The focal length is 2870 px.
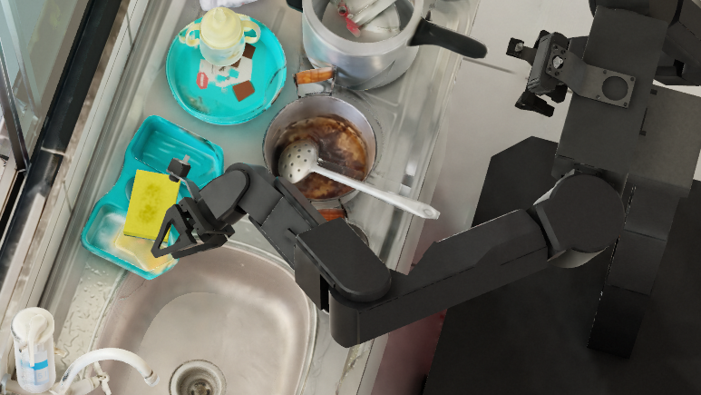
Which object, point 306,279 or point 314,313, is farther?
point 314,313

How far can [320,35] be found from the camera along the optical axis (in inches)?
178.28

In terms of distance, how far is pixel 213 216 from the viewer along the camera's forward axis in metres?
4.35

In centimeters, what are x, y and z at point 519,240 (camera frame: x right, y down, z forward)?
(24.8, 6.3, 421.7)

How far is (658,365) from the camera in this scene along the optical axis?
5201mm

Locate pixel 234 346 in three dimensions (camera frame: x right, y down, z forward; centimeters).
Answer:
(-18.8, 24.0, 463.5)

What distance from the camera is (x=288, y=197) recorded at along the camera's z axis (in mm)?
4292

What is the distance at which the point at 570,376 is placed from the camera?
5.19m

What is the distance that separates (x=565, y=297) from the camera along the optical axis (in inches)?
206.50

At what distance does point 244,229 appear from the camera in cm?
458.4

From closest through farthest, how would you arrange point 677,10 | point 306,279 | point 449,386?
point 306,279
point 677,10
point 449,386

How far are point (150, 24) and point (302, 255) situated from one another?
683 mm

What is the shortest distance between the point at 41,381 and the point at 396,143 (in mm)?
727

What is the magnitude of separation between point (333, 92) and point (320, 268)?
58.6 cm

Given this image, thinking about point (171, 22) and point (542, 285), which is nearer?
point (171, 22)

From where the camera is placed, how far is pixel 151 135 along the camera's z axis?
4.63m

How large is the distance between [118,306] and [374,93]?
1.784ft

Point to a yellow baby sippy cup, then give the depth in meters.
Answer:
[218, 54], 4.614 meters
